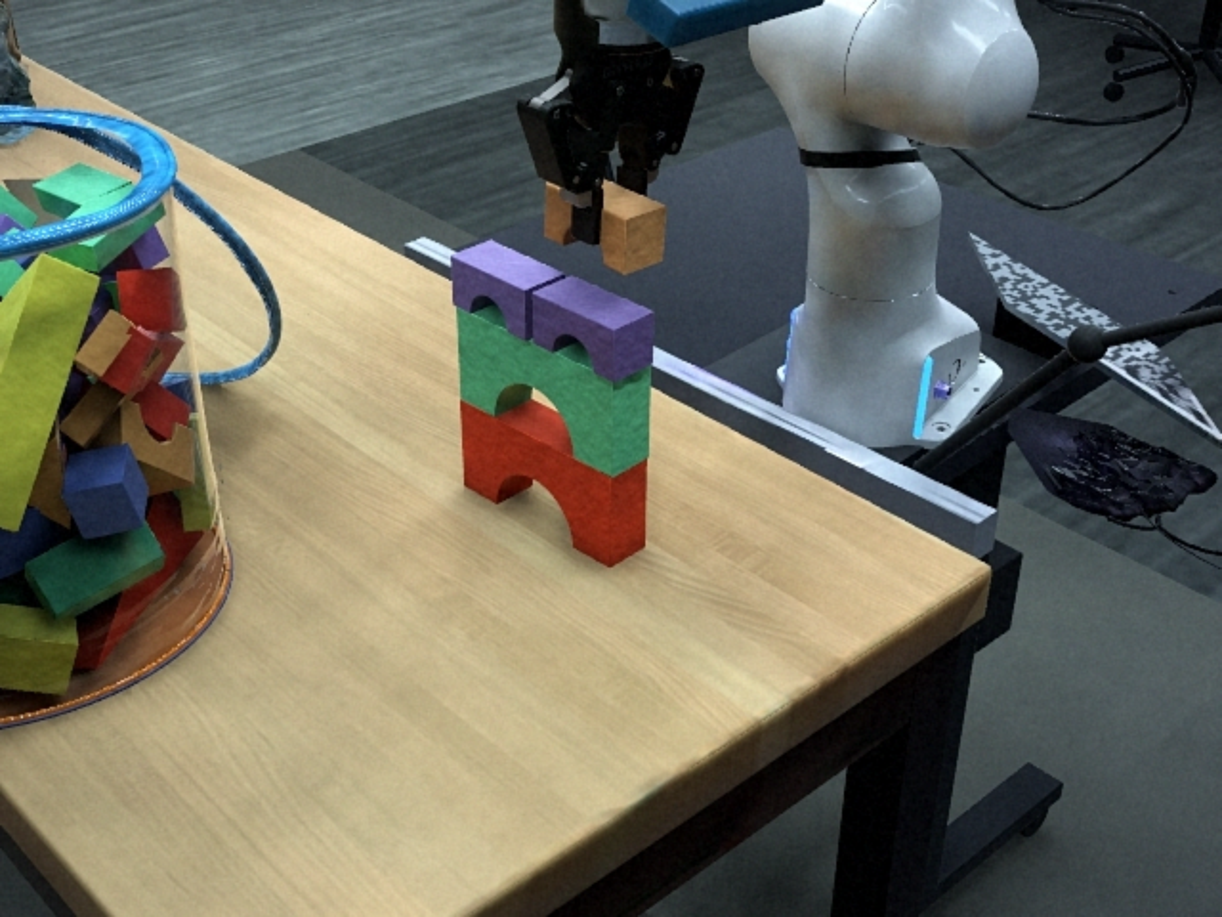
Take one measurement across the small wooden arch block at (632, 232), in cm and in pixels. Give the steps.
True span: about 5.2 cm
Endpoints: (631, 273), (634, 193)
Span in the image = sqrt((634 - 631)^2 + (273 - 193)^2) = 80 px
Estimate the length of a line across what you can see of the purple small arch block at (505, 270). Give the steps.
True span: about 4.5 cm
Endpoints: (487, 307), (515, 251)
Span in the image = sqrt((515 - 487)^2 + (307 - 251)^2) = 63 px
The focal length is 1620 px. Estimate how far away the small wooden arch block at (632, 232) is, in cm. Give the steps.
Distance from the camera = focal length * true span / span in the image = 1620 * 5.2 / 80 = 105.3 cm
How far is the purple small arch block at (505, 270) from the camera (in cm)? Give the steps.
Distance from the camera = focal length * true span / span in the image = 1620 * 4.5 / 63 = 115.7 cm
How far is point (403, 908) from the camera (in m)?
0.849
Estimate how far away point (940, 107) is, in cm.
122.7
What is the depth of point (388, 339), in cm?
138.8
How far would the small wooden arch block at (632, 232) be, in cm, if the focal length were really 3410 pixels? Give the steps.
Distance from the camera = focal length * true span / span in the image = 3410 * 5.2 / 80 = 221.7 cm
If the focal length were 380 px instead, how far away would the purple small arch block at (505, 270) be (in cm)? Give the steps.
Distance from the camera = focal length * true span / span in the image = 380 * 4.5 / 63 = 27.1 cm
